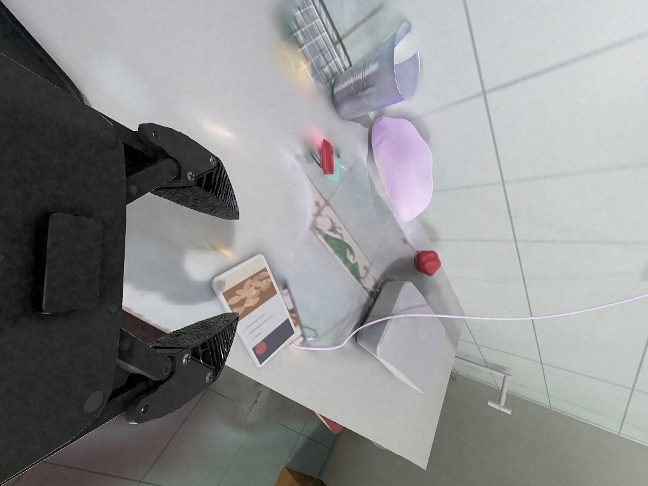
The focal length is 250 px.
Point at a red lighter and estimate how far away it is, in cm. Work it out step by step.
Pixel: (326, 166)
Edge pixels: (328, 142), (328, 174)
Apparent size = 174 - 142 = 32 px
True size ≈ 6.2 cm
Depth = focal length * true size / apparent size = 250 * 6.2 / 32 = 48.4 cm
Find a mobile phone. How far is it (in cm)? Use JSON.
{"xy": [252, 286], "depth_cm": 37.0}
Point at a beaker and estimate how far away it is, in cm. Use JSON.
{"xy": [386, 87], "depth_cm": 42.0}
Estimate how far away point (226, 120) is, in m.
0.35
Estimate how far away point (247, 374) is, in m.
0.37
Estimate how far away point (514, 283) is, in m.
0.78
